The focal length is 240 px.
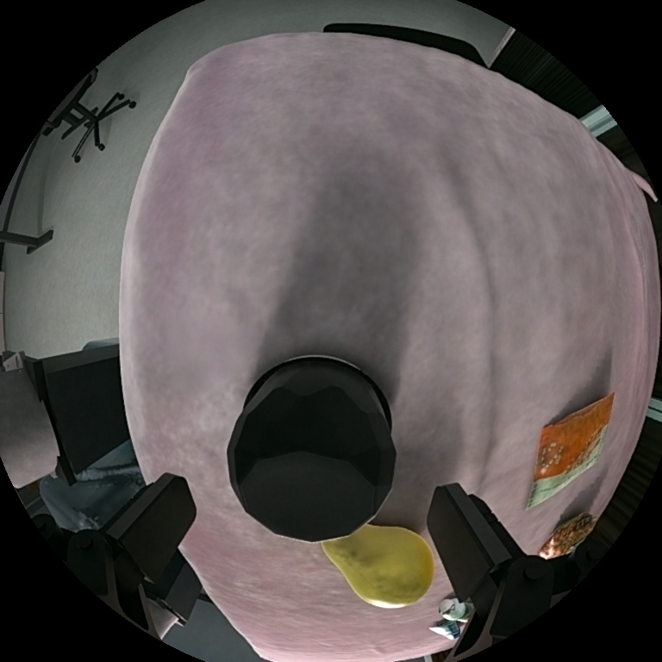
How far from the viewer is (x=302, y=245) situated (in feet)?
0.421

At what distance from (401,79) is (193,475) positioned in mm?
349

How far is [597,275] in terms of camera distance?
0.423ft

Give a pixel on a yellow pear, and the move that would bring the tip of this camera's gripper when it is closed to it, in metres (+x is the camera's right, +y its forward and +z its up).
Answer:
[396,583], offset (0.049, 0.019, -0.099)

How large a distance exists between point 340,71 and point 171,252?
194 millimetres

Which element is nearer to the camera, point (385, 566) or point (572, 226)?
point (385, 566)

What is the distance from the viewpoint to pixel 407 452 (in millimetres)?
139

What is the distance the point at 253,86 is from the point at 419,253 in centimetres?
18.8

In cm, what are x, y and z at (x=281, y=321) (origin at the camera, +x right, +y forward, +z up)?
(-2.7, 13.3, 0.5)

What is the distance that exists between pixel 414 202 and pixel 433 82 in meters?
0.140

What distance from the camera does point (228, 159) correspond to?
0.123 metres

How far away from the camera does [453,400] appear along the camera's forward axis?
5.32 inches

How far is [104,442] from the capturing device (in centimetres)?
22.2

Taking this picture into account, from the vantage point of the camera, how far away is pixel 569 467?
12.5 cm

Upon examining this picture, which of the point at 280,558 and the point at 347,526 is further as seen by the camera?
the point at 280,558

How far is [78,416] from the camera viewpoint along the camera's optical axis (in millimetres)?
182

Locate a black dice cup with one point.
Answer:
(294, 454)

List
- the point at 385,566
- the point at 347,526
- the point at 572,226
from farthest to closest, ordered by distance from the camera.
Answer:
the point at 572,226 > the point at 385,566 > the point at 347,526

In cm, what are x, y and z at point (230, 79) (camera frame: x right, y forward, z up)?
(-8.7, 11.6, 21.7)
